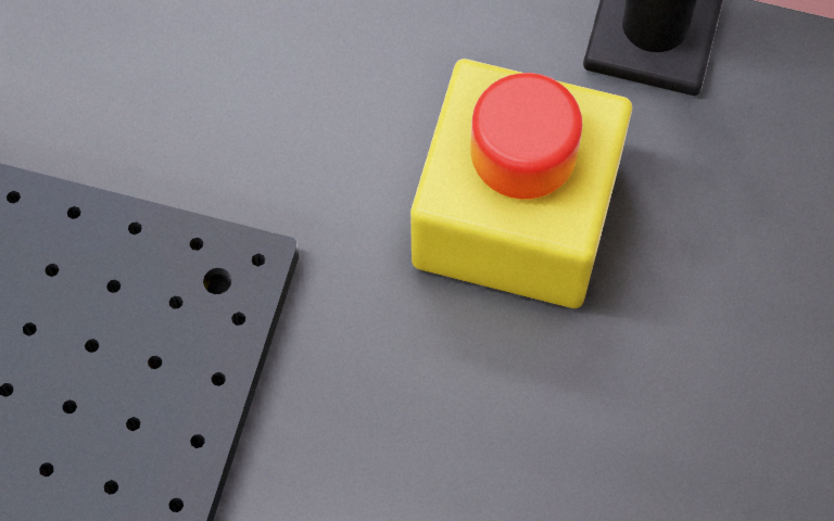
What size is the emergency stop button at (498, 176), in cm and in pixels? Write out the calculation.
Actual size ~ 7.0 cm
Endpoints: (426, 158), (609, 205)
Size in pixels = sqrt((609 - 426)**2 + (205 - 158)**2) = 189 px
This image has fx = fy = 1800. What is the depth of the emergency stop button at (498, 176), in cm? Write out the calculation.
Distance from the camera = focal length * actual size / size in pixels = 1800 * 7.0 / 189 = 66.7 cm
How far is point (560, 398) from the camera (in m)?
0.694
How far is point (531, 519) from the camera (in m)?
0.676
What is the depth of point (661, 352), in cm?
70.1
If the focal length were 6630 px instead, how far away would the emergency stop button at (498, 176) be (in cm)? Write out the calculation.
Distance from the camera = focal length * actual size / size in pixels = 6630 * 7.0 / 189 = 245.6 cm
